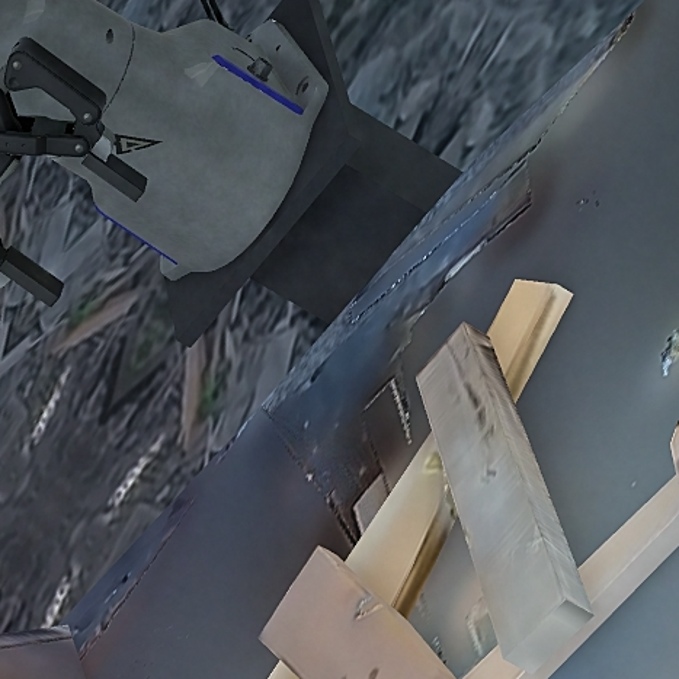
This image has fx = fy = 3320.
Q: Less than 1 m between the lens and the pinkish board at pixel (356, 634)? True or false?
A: false
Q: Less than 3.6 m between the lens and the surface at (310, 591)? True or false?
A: true
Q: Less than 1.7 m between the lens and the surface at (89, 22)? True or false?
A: false
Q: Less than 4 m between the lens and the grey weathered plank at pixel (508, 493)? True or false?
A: true
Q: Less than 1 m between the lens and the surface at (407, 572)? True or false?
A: false
